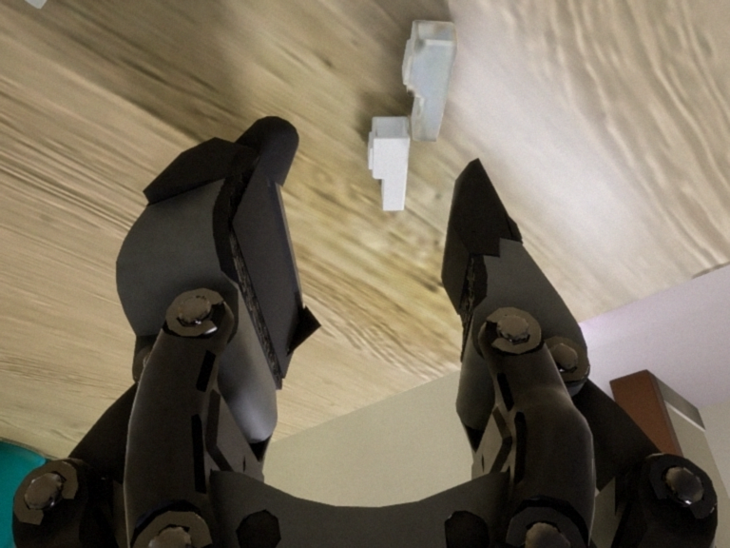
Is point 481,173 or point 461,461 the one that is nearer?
point 481,173

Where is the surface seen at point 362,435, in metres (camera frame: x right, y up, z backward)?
(-0.003, -0.230, -0.733)

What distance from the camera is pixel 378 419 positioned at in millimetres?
771

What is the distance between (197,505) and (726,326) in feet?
6.42

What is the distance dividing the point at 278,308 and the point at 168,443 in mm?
54

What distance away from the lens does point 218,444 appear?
72 mm

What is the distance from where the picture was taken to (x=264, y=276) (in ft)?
0.34

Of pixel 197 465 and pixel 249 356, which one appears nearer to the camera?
pixel 197 465

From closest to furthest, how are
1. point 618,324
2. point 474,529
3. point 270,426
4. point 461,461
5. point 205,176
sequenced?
point 474,529 → point 205,176 → point 270,426 → point 461,461 → point 618,324

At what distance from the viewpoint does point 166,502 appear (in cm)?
6.1

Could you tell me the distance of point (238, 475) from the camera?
0.227 feet

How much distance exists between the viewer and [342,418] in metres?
0.72

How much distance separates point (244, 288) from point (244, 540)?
43 mm

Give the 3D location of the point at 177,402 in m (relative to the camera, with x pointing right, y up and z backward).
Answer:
(-0.025, -0.017, -0.068)

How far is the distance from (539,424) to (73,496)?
0.217ft

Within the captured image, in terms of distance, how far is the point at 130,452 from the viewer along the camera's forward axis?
0.07 meters

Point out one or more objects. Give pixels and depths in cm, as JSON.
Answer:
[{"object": "white plastic connector", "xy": [382, 155], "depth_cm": 13.0}]

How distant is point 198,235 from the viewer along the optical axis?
83 millimetres
